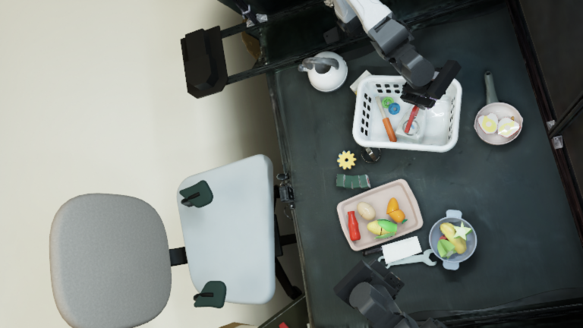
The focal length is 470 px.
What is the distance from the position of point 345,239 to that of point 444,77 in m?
0.558

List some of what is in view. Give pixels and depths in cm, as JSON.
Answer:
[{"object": "frying pan", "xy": [502, 110], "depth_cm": 129.2}, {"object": "white plastic basket", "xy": [441, 112], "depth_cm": 134.6}, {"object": "red bottle", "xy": [353, 221], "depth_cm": 135.3}, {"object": "white toy cleaver", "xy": [397, 253], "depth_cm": 131.7}, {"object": "white toy kettle", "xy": [318, 68], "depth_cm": 149.2}]

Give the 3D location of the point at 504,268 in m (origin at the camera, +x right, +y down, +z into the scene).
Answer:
(0.556, 0.272, 1.237)

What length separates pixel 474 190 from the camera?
4.233 feet

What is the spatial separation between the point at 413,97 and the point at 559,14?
348 mm

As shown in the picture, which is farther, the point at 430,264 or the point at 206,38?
the point at 206,38

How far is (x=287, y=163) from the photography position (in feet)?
4.854

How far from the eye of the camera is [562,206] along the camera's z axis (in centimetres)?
121.6

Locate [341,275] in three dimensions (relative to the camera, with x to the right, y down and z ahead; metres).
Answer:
(0.144, 0.322, 1.371)

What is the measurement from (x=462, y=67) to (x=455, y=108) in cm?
19.2

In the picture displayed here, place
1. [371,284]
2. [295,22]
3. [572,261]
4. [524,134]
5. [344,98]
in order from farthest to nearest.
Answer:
1. [295,22]
2. [344,98]
3. [524,134]
4. [572,261]
5. [371,284]

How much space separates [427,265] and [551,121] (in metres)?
0.500

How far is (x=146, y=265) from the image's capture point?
66.41 inches

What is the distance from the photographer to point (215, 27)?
5.289 ft

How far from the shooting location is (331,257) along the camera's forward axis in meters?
1.388

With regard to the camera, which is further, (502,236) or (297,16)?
(297,16)

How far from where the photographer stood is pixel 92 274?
1.476 m

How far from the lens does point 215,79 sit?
156.5 cm
